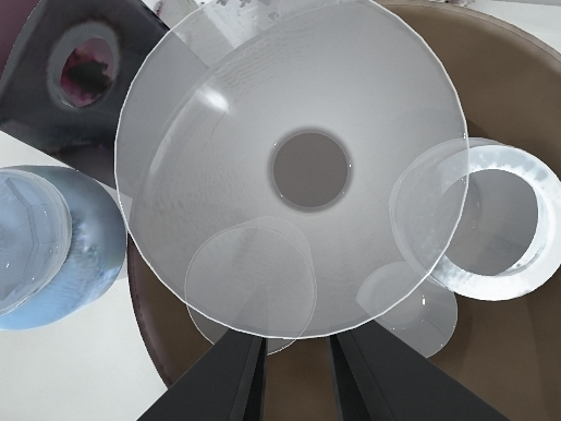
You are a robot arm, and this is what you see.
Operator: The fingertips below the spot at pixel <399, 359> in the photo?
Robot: no
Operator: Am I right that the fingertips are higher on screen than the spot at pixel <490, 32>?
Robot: no
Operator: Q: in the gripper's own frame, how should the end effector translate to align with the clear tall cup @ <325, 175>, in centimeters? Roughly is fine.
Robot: right 2 cm, then up 1 cm
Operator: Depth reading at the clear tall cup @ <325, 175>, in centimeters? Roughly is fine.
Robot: approx. 18 cm
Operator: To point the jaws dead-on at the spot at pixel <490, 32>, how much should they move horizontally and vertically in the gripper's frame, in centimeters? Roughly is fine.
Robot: right 7 cm, then up 9 cm
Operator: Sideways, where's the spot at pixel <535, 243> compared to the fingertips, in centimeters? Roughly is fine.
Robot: right 10 cm
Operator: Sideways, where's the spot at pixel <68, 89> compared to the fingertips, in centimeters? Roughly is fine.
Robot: left 11 cm
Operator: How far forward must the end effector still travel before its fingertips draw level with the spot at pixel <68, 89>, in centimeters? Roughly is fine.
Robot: approx. 7 cm
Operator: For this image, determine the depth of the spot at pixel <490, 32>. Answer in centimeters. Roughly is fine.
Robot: approx. 10 cm
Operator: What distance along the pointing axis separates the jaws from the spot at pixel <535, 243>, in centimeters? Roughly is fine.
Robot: approx. 2 cm
